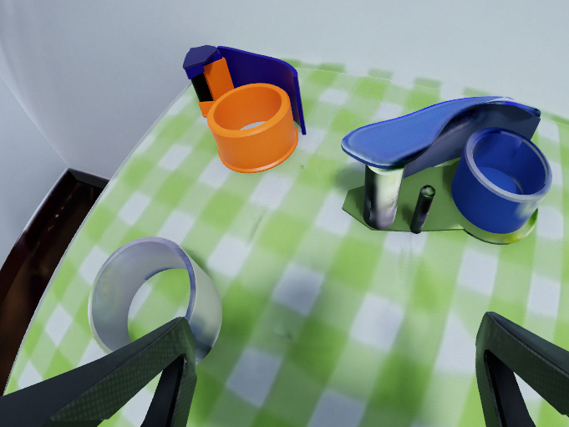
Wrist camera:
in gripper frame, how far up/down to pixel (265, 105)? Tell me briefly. It's 48 millimeters up in the gripper's frame.
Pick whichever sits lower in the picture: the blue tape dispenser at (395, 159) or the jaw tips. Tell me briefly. The jaw tips are lower in the picture.
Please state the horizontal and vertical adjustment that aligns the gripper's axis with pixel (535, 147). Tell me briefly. Move 158 millimeters right and 34 millimeters up.
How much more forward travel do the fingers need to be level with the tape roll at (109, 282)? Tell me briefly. 78 millimeters ahead.
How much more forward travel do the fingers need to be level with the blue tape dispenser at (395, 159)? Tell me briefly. 110 millimeters ahead.
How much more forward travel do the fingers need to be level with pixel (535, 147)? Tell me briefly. 144 millimeters ahead.
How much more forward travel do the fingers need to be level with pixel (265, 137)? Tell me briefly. 178 millimeters ahead.
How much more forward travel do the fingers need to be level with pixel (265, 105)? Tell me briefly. 236 millimeters ahead.
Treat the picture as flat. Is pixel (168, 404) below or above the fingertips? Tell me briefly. Pixel (168, 404) appears below the fingertips in the picture.
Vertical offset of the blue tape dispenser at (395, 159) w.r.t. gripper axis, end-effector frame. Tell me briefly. A correction of 28 millimeters up.
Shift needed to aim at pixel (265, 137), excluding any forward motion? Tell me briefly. Translate 52 millimeters left and 28 millimeters up.
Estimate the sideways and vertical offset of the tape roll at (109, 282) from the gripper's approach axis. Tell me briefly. You'd move 153 millimeters left and 46 millimeters down.
